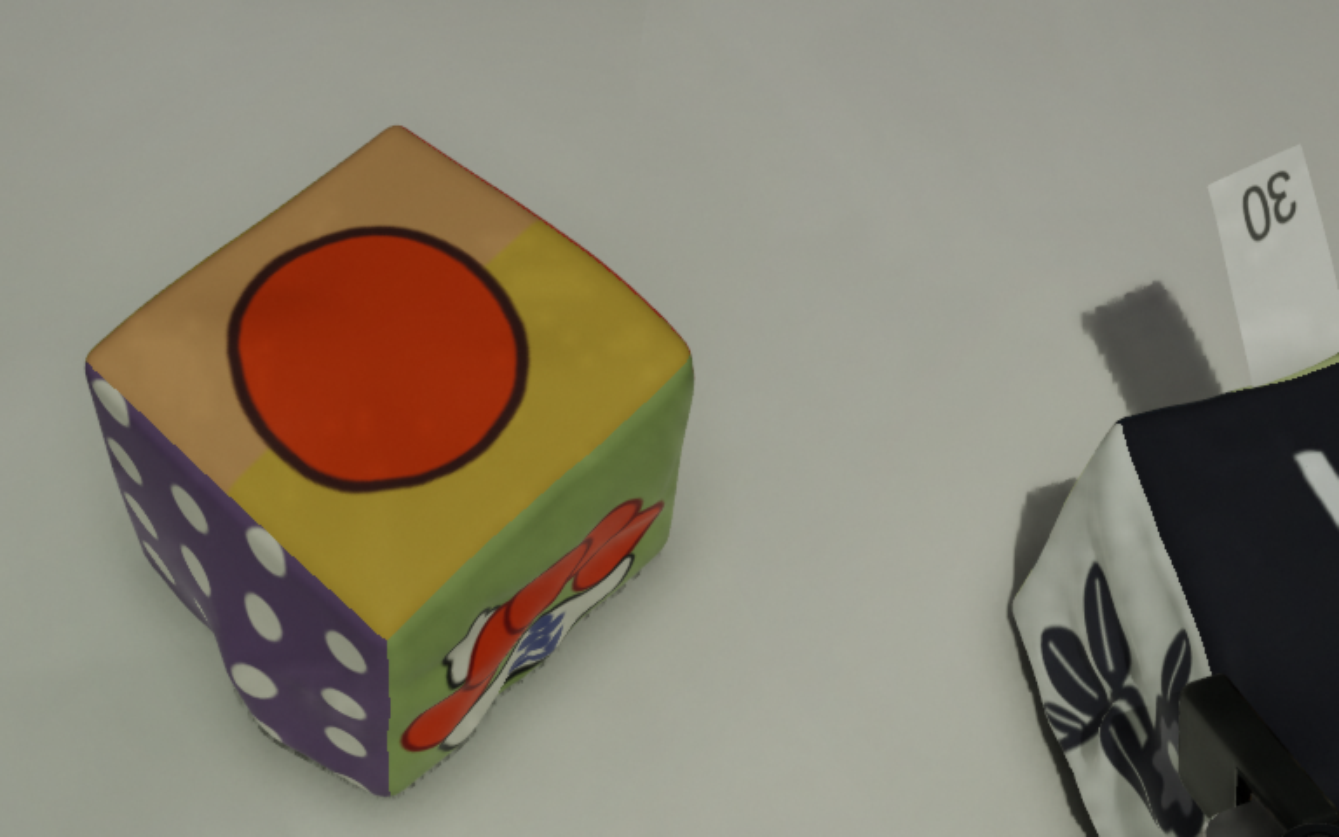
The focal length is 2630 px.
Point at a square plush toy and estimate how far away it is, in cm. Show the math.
Pixel: (319, 508)
Edges: (198, 620), (583, 249)
Size in pixels = sqrt((583 - 198)^2 + (620 - 249)^2) = 535 px
Real size: about 9.4 cm
Distance from the camera = focal length * real size / size in pixels = 2630 * 9.4 / 535 = 46.2 cm
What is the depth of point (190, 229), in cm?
53.8
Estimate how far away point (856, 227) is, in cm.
55.0
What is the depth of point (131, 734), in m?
0.486
